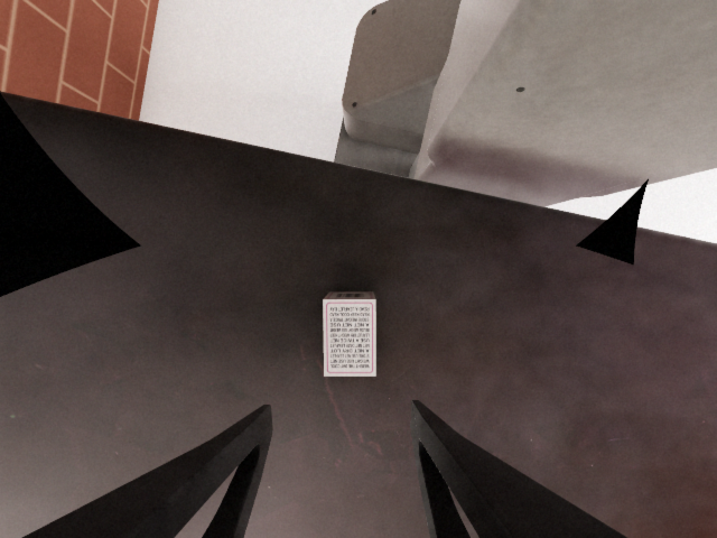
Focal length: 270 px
If I'm looking through this camera, how far away is pixel [510, 111]? In m, please. Answer in JSON. Answer: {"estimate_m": 0.17}
How far does the camera sit from pixel [643, 63]? In m, please. Answer in JSON. Answer: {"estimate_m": 0.12}
Compute the depth of pixel [706, 52] in camera coordinates. In m, please. Answer in JSON. Answer: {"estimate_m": 0.11}
Give the depth of pixel [659, 50] relative to the camera. In m, please. Answer in JSON. Answer: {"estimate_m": 0.11}
Estimate how far pixel [12, 262] lies from pixel [659, 50] in the physical scene. In m, please. Answer in JSON. Answer: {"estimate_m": 0.19}
How far is pixel [415, 122] from where the picture was taken? In m, please. Answer in JSON. Answer: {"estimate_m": 0.54}
Q: distance between pixel [510, 111] and pixel [643, 63]? In m, please. Answer in JSON. Answer: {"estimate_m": 0.06}
Kindly provide the distance between pixel [68, 189] and pixel [415, 122]. In m, please. Answer in JSON. Answer: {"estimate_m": 0.61}
